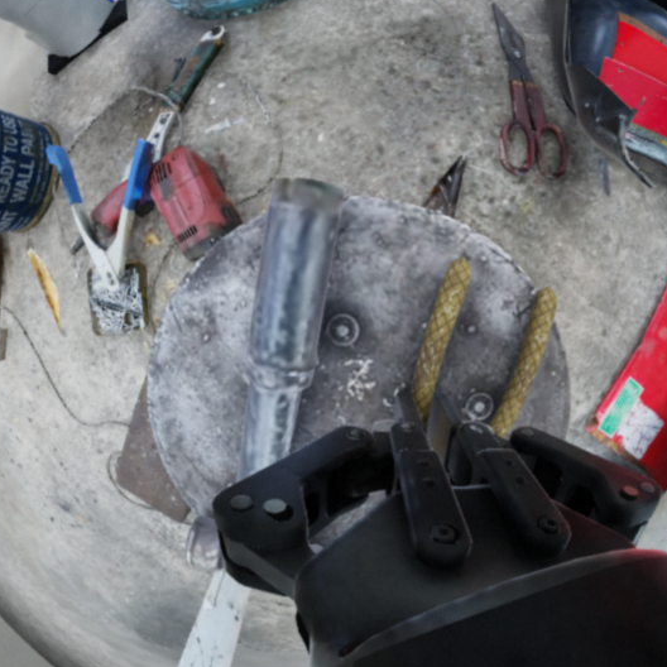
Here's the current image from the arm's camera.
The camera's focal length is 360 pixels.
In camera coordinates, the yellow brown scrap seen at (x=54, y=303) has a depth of 474 millimetres.
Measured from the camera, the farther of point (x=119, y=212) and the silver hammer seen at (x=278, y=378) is point (x=119, y=212).
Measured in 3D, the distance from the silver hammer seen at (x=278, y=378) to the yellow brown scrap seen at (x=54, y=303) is 563 millimetres.
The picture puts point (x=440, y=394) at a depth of 154 millimetres.
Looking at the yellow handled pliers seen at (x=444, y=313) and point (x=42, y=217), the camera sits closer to the yellow handled pliers seen at (x=444, y=313).
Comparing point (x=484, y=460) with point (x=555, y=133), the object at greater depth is point (x=555, y=133).
